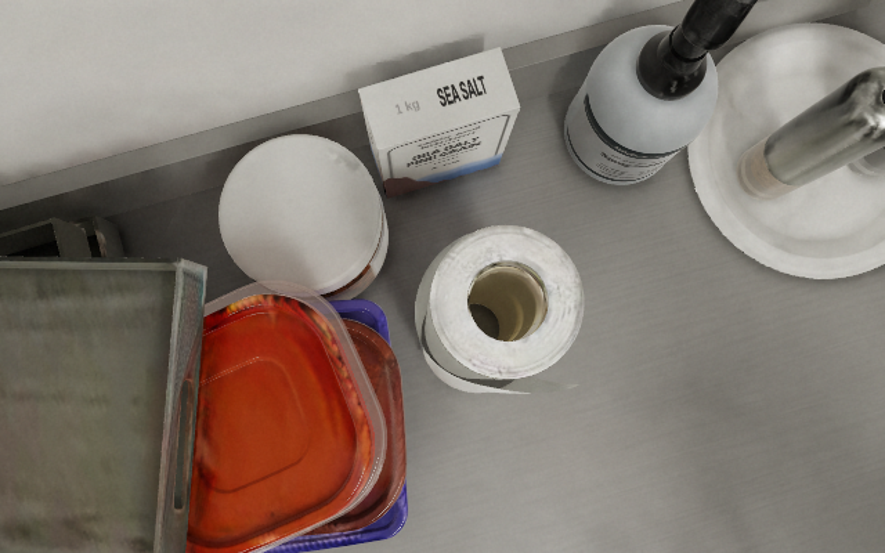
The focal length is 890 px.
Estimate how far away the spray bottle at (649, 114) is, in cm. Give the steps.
Physical size ≈ 9.0 cm
Edges: (589, 72), (689, 143)
Size in pixels = √((689 - 589)² + (143 - 72)²) = 123 px
Distance = focal length × physical size / size in pixels = 890 × 9.0 / 123 = 65.1 cm
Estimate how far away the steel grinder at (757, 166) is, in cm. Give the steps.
Physical size ≈ 4.7 cm
Edges: (747, 150), (778, 197)
Size in pixels = √((778 - 747)² + (197 - 150)²) = 56 px
Distance = focal length × physical size / size in pixels = 890 × 4.7 / 56 = 74.7 cm
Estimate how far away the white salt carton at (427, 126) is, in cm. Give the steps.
Physical size ≈ 10.5 cm
Edges: (370, 144), (518, 100)
Size in pixels = √((518 - 370)² + (144 - 100)²) = 154 px
Distance = focal length × physical size / size in pixels = 890 × 10.5 / 154 = 60.7 cm
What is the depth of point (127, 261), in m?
0.535
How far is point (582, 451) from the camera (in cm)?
74.5
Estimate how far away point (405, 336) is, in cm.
75.2
